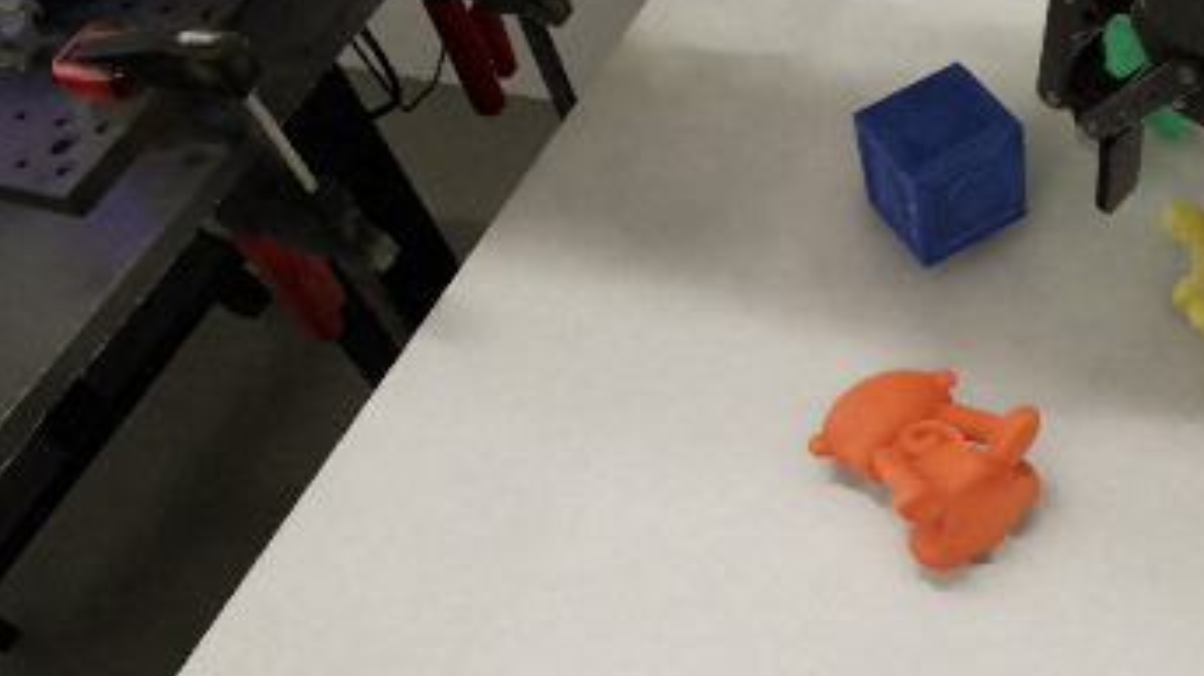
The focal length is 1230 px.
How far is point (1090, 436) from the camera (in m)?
0.486
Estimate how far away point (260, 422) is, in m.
1.458
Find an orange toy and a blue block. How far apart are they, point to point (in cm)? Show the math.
Orange toy: at (887, 411), depth ~ 46.7 cm
Blue block: at (918, 176), depth ~ 50.7 cm
Difference across the image ~ 9.9 cm
Depth difference = 50.7 - 46.7 = 4.0 cm
Distance = sqrt(difference across the image**2 + depth difference**2) = sqrt(9.9**2 + 4.0**2) = 10.7 cm
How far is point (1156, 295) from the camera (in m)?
0.518
